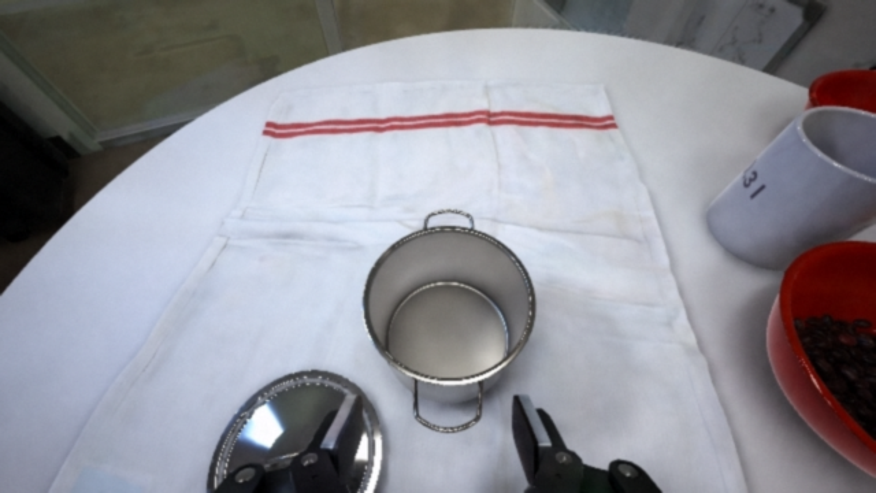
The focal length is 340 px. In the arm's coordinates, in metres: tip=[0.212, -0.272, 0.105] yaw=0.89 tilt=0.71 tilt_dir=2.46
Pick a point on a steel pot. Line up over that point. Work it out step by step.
Steel pot: at (433, 345)
Where the gripper would land: (437, 419)
Offset right in the image ≈ -0.003 m
Offset up in the image ≈ 0.047 m
Image right, in the arm's axes = (cos(yaw), sin(yaw)) = (cos(0.89), sin(0.89)) = (0.629, 0.777)
Image up, in the arm's axes = (-sin(yaw), cos(yaw)) = (-0.777, 0.629)
Move = offset right · image right + offset up · image up = -0.003 · (0.629, 0.777) + 0.047 · (-0.777, 0.629) = (-0.038, 0.027) m
New position = tip + move = (0.212, -0.272) + (-0.038, 0.027) = (0.174, -0.245) m
Length of the move = √((-0.038)² + 0.027²) = 0.047 m
Lined up already (within 0.02 m)? 0.047 ≥ 0.02, so no
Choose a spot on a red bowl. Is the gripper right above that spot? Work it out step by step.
Red bowl: at (853, 291)
Where the gripper would land: (437, 419)
Offset right in the image ≈ 0.293 m
Offset up in the image ≈ 0.077 m
Image right, in the arm's axes = (cos(yaw), sin(yaw)) = (cos(0.89), sin(0.89)) = (0.629, 0.777)
Image up, in the arm's axes = (-sin(yaw), cos(yaw)) = (-0.777, 0.629)
Move = offset right · image right + offset up · image up = 0.293 · (0.629, 0.777) + 0.077 · (-0.777, 0.629) = (0.124, 0.276) m
New position = tip + move = (0.212, -0.272) + (0.124, 0.276) = (0.336, 0.004) m
Length of the move = √(0.124² + 0.276²) = 0.303 m
Lined up (within 0.02 m)? 0.303 ≥ 0.02, so no
